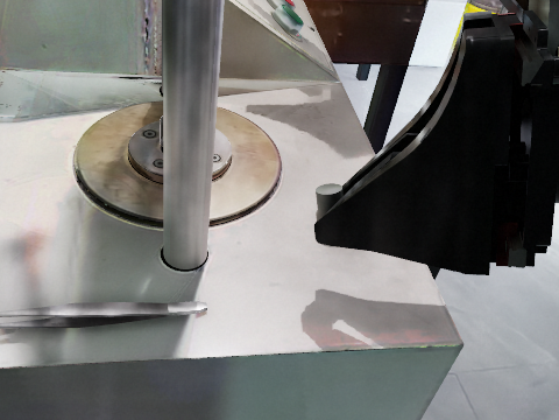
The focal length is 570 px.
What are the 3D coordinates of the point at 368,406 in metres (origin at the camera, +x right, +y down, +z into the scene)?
(0.052, 0.114, 0.333)

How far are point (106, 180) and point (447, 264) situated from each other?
0.214 m

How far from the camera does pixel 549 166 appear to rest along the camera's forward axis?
220mm

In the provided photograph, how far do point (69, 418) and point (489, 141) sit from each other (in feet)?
0.796

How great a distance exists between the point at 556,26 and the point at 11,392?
0.282m

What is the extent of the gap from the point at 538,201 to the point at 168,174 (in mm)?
164

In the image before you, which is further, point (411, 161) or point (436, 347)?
point (436, 347)

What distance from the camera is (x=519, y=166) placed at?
23.3cm

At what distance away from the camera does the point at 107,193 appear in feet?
1.143

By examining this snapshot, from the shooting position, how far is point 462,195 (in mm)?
238

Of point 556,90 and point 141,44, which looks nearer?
point 556,90

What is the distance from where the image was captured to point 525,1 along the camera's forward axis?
645mm

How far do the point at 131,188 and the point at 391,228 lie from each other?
171 mm

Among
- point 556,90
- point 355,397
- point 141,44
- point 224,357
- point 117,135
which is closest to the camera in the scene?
point 556,90

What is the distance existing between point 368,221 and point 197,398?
0.129 metres

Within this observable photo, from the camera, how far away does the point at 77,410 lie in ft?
0.950

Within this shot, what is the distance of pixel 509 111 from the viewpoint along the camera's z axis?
0.218 m

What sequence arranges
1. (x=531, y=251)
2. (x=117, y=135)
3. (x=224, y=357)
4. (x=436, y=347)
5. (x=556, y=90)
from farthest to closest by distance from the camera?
(x=117, y=135) → (x=436, y=347) → (x=224, y=357) → (x=531, y=251) → (x=556, y=90)

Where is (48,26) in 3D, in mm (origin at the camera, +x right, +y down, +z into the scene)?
(-175, -139, 430)

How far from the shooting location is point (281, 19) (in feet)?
1.599

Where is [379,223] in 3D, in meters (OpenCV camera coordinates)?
(0.047, 0.006, 0.269)

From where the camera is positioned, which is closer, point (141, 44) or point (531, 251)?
point (531, 251)

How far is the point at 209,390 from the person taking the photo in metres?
0.296
